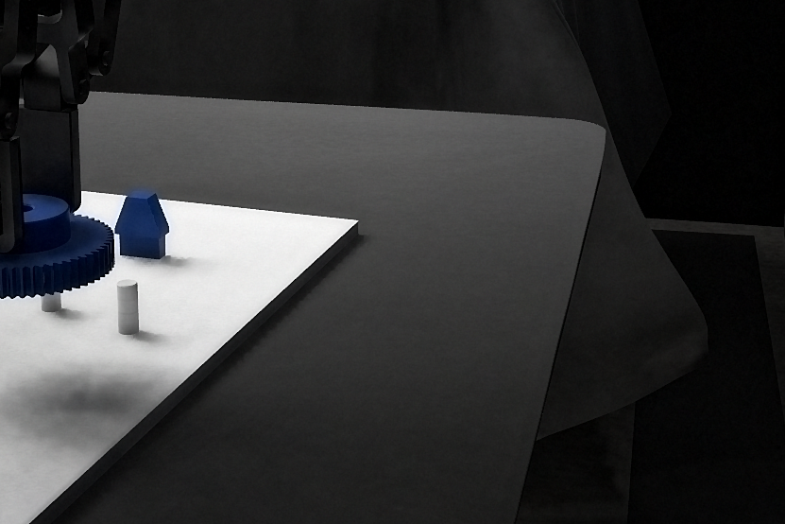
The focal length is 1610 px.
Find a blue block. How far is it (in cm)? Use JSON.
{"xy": [149, 219], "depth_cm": 66.5}
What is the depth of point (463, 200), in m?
0.774
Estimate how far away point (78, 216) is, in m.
0.567
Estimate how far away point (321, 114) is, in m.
0.936
